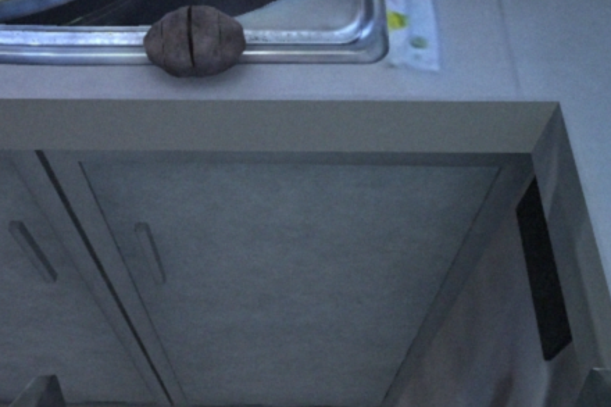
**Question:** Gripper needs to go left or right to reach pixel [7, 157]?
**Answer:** left

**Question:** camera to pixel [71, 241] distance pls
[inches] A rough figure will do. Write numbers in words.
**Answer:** twenty-one inches

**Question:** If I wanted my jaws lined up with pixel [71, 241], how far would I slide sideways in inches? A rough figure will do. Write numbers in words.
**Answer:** left six inches

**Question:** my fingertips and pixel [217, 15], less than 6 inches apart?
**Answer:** no

